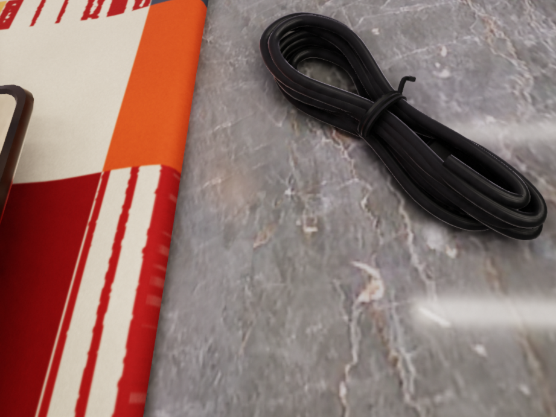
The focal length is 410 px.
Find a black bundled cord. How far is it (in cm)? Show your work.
Location: (399, 134)
Edges: (269, 24), (538, 236)
Size in pixels = sqrt((538 - 269)**2 + (236 - 24)**2) = 342 px
Actual size ~ 11.2 cm
Depth = focal length * actual size / size in pixels = 410 * 11.2 / 342 = 13.4 cm
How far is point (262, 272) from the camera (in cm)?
12.3
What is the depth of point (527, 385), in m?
0.101
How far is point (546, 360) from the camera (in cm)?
10.3
